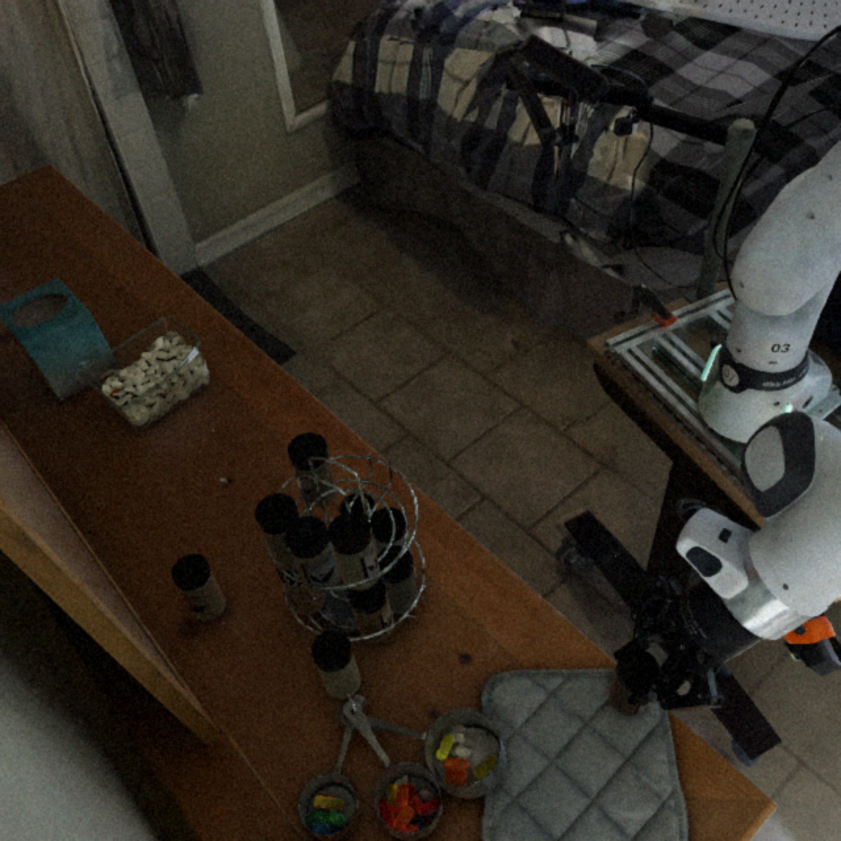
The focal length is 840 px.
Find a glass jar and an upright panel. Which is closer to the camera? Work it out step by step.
Glass jar: pixel (352, 565), depth ~ 87.7 cm
Upright panel: pixel (91, 594), depth ~ 73.4 cm
Comparison: 73.4 < 87.7
Closer to the camera: upright panel
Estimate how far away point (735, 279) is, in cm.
104.2
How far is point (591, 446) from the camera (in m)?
2.31
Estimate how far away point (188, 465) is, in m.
1.24
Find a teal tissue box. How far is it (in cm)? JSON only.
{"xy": [45, 310], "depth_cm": 137.0}
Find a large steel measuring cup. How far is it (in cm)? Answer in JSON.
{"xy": [489, 744], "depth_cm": 93.2}
